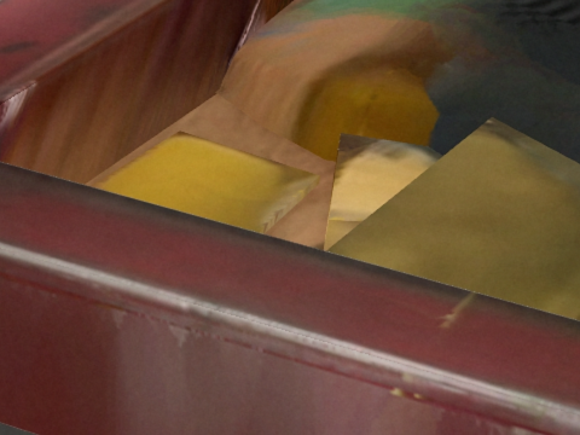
Input: Give me the range from the camera to the point at (x=425, y=175).
Output: about 64.7 cm
Input: Estimate depth: the point at (x=399, y=189).
Output: about 65.6 cm
Input: Based on this photo, what's the distance between the point at (x=326, y=145) and the point at (x=440, y=261)?
Output: about 8.4 cm
Input: Let me know the depth of the point at (x=314, y=70).
Output: about 70.3 cm
Input: the camera and the point at (x=440, y=261) more than 30 cm apart?
Output: yes
Input: What's the straight distance from the point at (x=479, y=191) over to the point at (x=399, y=189)?
Output: about 2.3 cm
